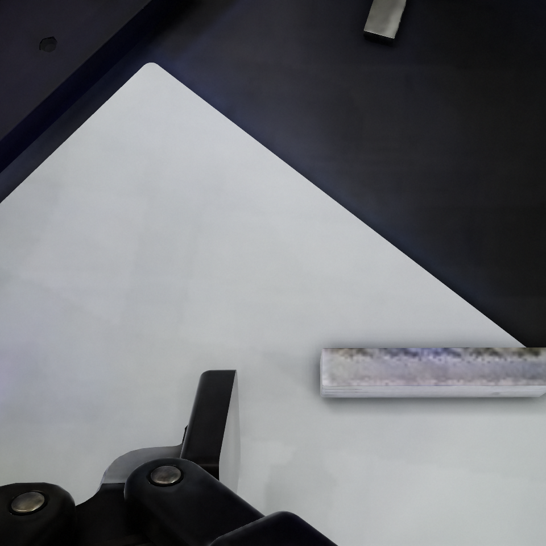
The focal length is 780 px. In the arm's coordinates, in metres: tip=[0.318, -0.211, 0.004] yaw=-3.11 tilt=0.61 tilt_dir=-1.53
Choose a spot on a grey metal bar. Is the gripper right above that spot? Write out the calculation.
Grey metal bar: pixel (380, 24)
Going straight down, the gripper lands at: (411, 411)
Error right in the image ≈ -0.003 m
Error up in the image ≈ 0.122 m
Image right, in the arm's axes = (cos(yaw), sin(yaw)) = (cos(-3.11), sin(-3.11)) = (-1.000, -0.032)
Image up, in the arm's axes = (-sin(yaw), cos(yaw)) = (0.032, -1.000)
Move = error right · image right + error up · image up = -0.003 · (-1.000, -0.032) + 0.122 · (0.032, -1.000) = (0.007, -0.122) m
New position = tip + move = (0.318, -0.211) + (0.007, -0.122) = (0.325, -0.333) m
Distance to move = √(0.007² + (-0.122)²) = 0.122 m
Lined up (within 0.02 m)? 0.122 ≥ 0.02, so no
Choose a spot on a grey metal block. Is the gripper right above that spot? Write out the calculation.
Grey metal block: pixel (501, 380)
Going straight down, the gripper lands at: (411, 411)
Error right in the image ≈ 0.021 m
Error up in the image ≈ 0.005 m
Image right, in the arm's axes = (cos(yaw), sin(yaw)) = (cos(-3.11), sin(-3.11)) = (-1.000, -0.032)
Image up, in the arm's axes = (-sin(yaw), cos(yaw)) = (0.032, -1.000)
Move = error right · image right + error up · image up = 0.021 · (-1.000, -0.032) + 0.005 · (0.032, -1.000) = (-0.021, -0.006) m
New position = tip + move = (0.318, -0.211) + (-0.021, -0.006) = (0.297, -0.217) m
Distance to move = √((-0.021)² + (-0.006)²) = 0.022 m
Lined up (within 0.02 m)? 0.022 ≥ 0.02, so no
